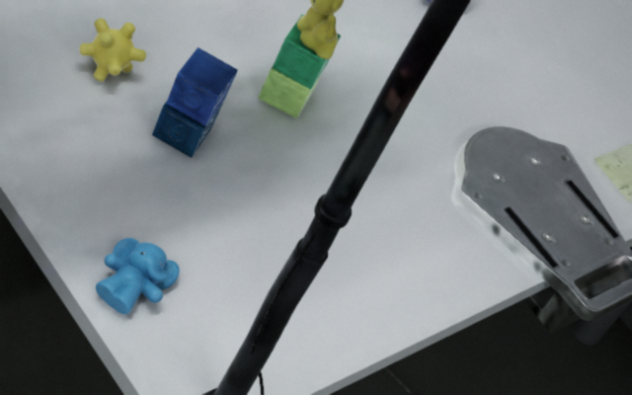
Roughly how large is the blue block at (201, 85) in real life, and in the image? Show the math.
Physical size: about 7.3 cm
Edges: (185, 114), (217, 58)
Size in the image = sqrt((217 - 185)^2 + (114 - 58)^2) = 64 px
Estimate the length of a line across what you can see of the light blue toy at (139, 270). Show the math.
Physical size: about 8.5 cm
Edges: (108, 305), (160, 248)
Size in the image = sqrt((160 - 108)^2 + (305 - 248)^2) = 77 px
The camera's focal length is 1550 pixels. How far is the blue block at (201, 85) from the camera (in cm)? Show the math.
Depth = focal length * physical size / size in the image = 1550 * 7.3 / 64 = 176.8 cm
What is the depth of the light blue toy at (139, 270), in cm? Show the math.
Depth = focal length * physical size / size in the image = 1550 * 8.5 / 77 = 171.1 cm
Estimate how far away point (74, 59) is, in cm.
183.9
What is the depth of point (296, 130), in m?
1.883
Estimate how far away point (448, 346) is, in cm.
258.3
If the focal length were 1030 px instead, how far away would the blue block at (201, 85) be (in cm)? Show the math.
Depth = focal length * physical size / size in the image = 1030 * 7.3 / 64 = 117.5 cm
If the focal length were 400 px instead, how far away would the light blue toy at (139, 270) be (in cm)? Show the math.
Depth = focal length * physical size / size in the image = 400 * 8.5 / 77 = 44.2 cm
